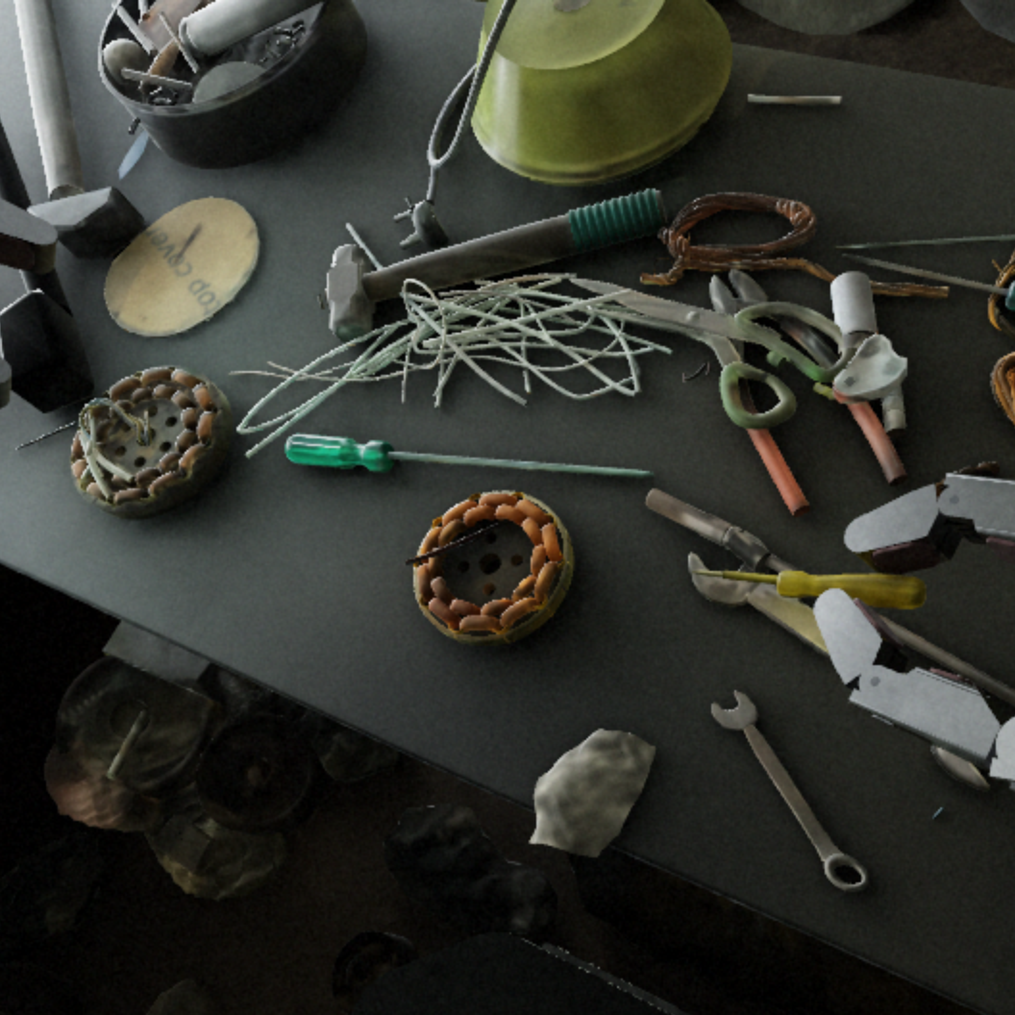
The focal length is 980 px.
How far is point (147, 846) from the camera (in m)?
1.518
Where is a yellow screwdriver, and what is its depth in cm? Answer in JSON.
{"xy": [910, 596], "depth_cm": 51.6}
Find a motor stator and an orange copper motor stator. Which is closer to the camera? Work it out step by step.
Motor stator: at (172, 441), depth ~ 76.4 cm
Orange copper motor stator: at (516, 512), depth ~ 66.6 cm
Compare the depths: 66.6 < 76.4
Closer: orange copper motor stator
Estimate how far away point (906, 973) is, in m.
0.538
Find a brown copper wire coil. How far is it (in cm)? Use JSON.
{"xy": [717, 254], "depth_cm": 73.0}
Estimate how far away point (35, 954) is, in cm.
149.1
